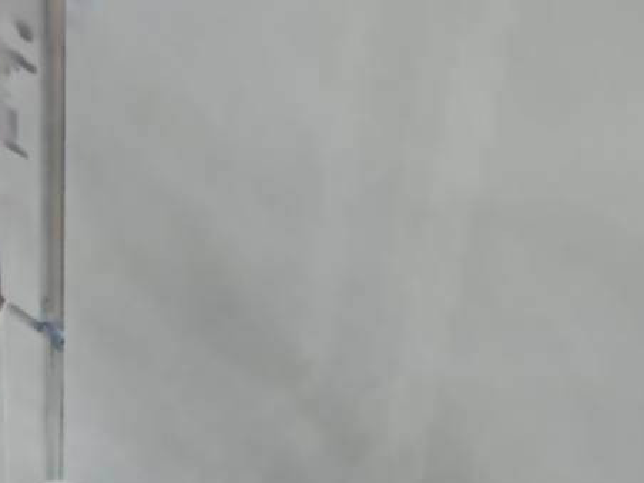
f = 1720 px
Find the depth of pixel (33, 418). [cm] Just the number.
146.1

Find the depth of pixel (64, 428). [cm] Just the number.
143.7

Find the depth of pixel (177, 19). [cm] Just the number.
108.2

